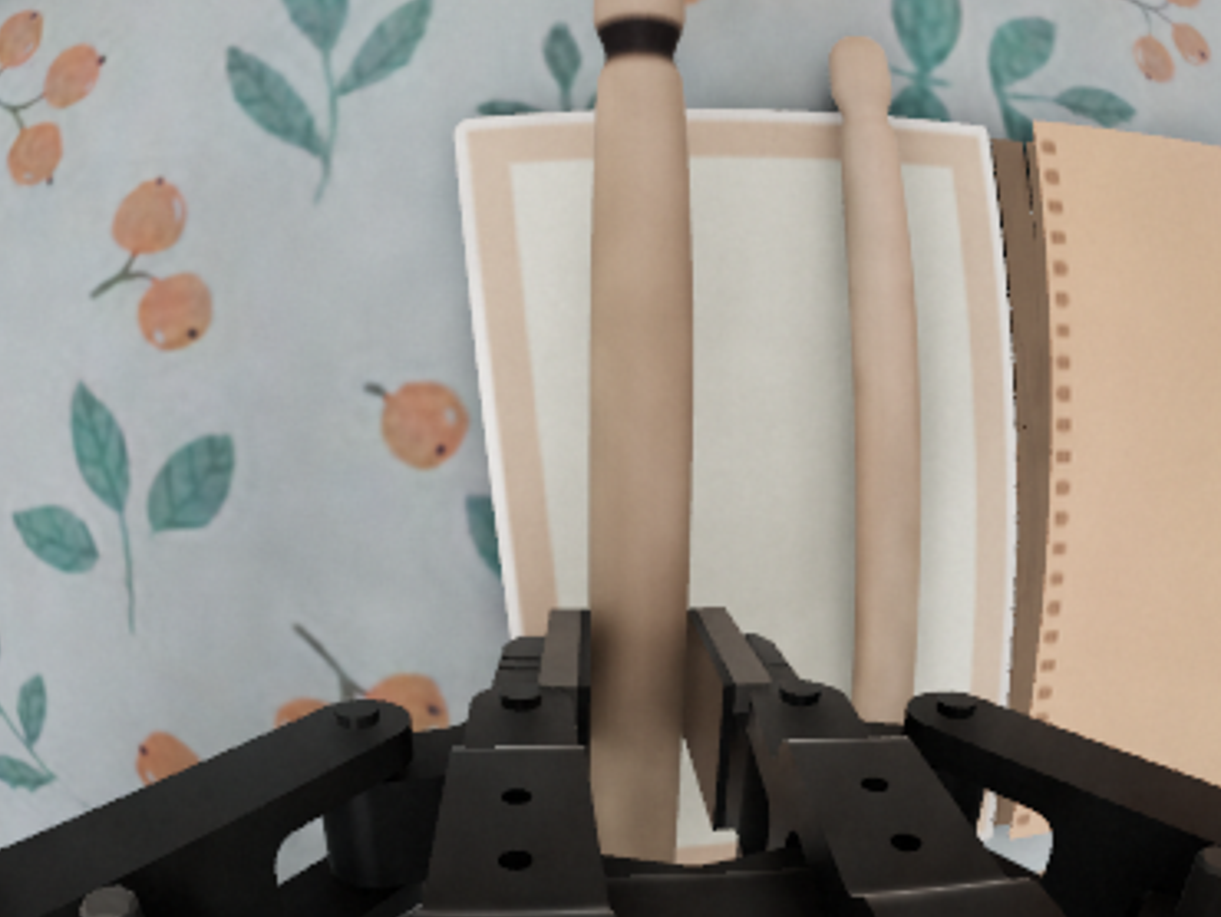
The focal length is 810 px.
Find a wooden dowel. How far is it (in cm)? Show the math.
Pixel: (638, 760)
Opposite edges: (588, 400), (693, 400)
Span in the image = 693 − 588 = 105 px
Actual span ≈ 1.6 cm
Distance from the camera = focal length × actual span ÷ span in the image = 810 × 1.6 ÷ 105 = 12.3 cm
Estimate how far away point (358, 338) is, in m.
0.199
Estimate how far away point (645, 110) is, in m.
0.111
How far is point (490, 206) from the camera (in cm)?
18.5
